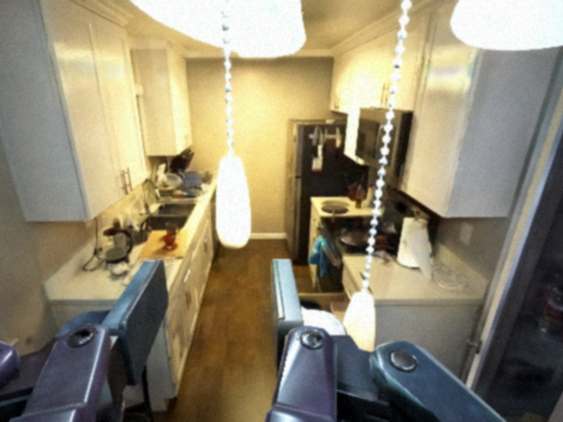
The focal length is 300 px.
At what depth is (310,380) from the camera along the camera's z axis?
0.062 metres

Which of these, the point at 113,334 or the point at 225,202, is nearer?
the point at 113,334

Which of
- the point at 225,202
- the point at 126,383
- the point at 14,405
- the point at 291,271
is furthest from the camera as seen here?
the point at 225,202

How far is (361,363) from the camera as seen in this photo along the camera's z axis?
0.239 feet

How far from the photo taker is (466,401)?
2.34 inches

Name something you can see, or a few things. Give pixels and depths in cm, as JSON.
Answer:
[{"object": "glass electric kettle", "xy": [119, 244], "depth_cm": 182.7}]

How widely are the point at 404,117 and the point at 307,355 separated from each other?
78.57 inches

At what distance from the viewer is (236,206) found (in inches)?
5.08

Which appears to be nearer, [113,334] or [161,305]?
[113,334]

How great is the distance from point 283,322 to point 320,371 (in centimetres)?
1.9

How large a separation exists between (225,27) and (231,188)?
6.0 cm

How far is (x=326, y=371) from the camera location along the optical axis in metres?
0.064

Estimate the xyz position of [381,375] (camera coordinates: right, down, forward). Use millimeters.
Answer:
(20, 34, 65)

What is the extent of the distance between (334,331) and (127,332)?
0.055m

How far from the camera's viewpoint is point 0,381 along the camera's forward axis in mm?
59

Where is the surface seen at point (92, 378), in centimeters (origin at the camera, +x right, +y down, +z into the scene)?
(-3.8, 3.4, 5.8)

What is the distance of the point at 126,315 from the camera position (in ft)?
0.257

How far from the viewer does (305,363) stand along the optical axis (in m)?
0.066
